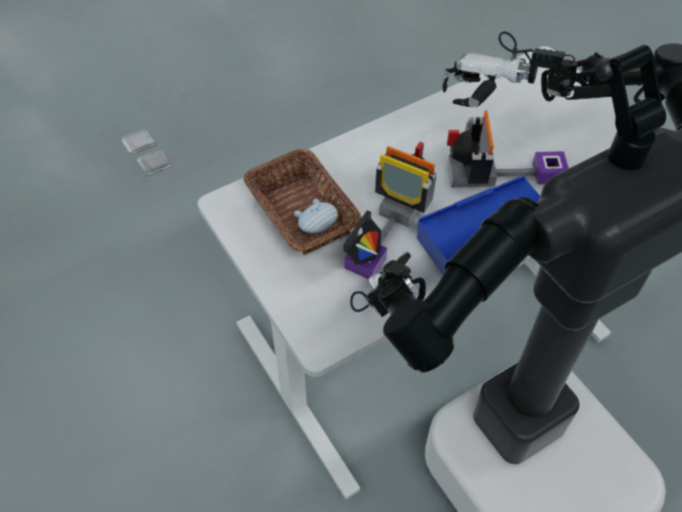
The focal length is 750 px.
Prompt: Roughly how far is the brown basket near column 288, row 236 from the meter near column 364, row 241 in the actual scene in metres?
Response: 0.19 m

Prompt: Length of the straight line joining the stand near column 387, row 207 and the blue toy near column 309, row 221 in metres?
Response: 0.21 m

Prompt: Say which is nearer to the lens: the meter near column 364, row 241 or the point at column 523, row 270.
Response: the meter near column 364, row 241

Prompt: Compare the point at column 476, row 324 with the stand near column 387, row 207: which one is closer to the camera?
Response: the stand near column 387, row 207

